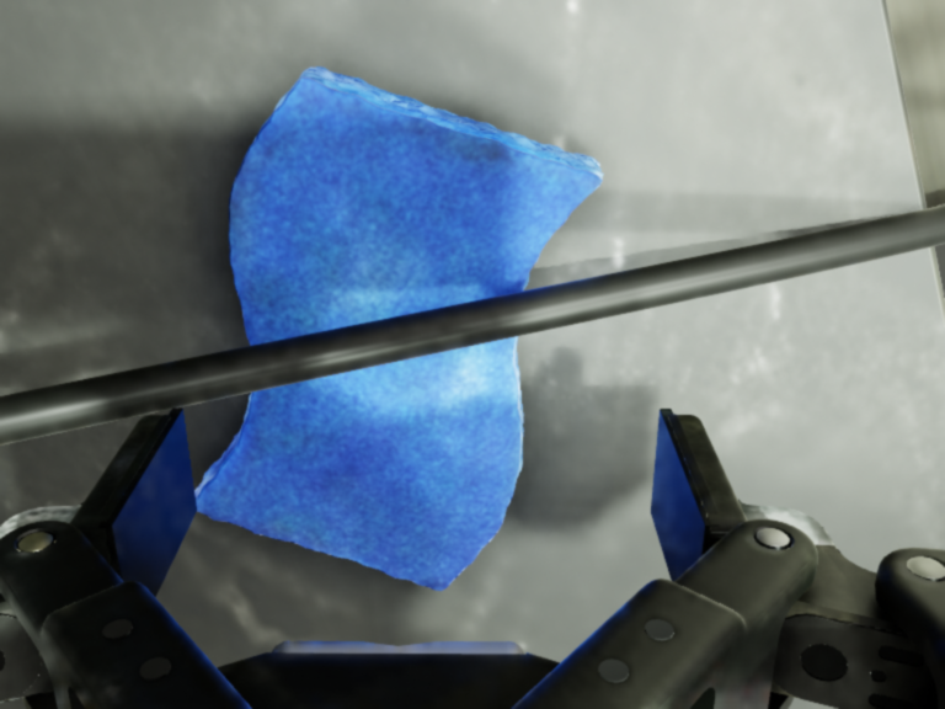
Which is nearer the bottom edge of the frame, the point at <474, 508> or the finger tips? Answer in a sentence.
The point at <474, 508> is nearer the bottom of the frame than the finger tips.
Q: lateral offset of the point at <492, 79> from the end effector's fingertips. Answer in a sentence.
The left/right displacement of the point at <492, 79> relative to the tool tip is 1.4 cm to the right.
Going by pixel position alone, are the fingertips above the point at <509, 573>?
Yes.
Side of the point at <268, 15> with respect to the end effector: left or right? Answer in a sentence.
Aligning the TCP with the point at <268, 15> requires a shift to the left.
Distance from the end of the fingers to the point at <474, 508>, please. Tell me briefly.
Distance from the fingertips to the point at <474, 508>: 5.1 cm.
